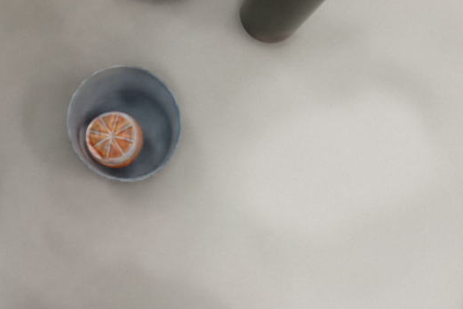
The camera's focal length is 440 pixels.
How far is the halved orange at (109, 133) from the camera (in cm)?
43.2
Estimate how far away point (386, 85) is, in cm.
49.8
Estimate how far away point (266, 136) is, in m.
0.486
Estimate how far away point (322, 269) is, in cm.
47.6
